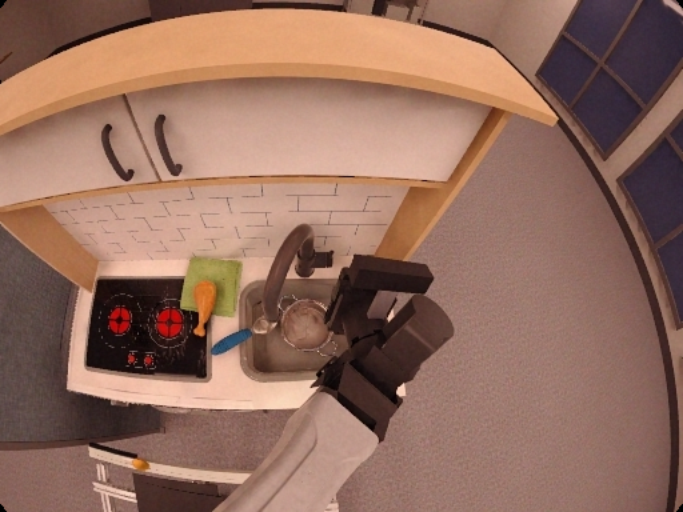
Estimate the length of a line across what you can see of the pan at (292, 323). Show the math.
Real size ≈ 10.1 cm
Edge pixels: (300, 350), (314, 300)
Size in the image = sqrt((314 - 300)^2 + (350 - 300)^2) = 52 px
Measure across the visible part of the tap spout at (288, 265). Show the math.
Real size ≈ 13.4 cm
Edge pixels: (264, 314), (309, 224)
Size in the image = sqrt((309 - 264)^2 + (314 - 224)^2) = 101 px
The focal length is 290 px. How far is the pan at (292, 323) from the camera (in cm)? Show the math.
Distance = focal length * real size / size in the image = 290 * 10.1 / 52 = 56.3 cm
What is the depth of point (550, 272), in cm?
145.9
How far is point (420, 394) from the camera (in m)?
1.061
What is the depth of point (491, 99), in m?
0.146
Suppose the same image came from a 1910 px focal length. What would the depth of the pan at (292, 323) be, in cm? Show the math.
Distance = focal length * real size / size in the image = 1910 * 10.1 / 52 = 371.0 cm
